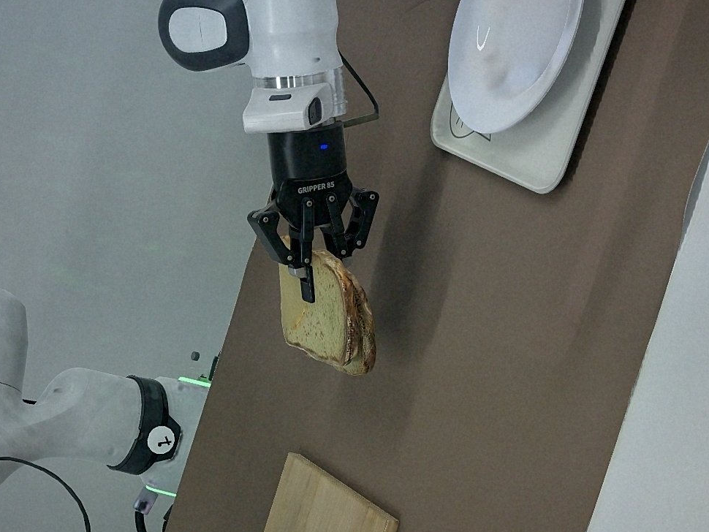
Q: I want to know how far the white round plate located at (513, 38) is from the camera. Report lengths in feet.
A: Approx. 7.0 ft
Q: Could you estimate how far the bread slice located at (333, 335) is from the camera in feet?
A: Approx. 7.0 ft
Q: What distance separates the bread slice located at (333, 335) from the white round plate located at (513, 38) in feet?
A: Approx. 1.1 ft
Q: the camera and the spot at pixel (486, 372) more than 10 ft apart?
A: No
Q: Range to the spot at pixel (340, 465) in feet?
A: Approx. 7.5 ft
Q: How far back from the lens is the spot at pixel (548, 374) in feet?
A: Approx. 6.5 ft
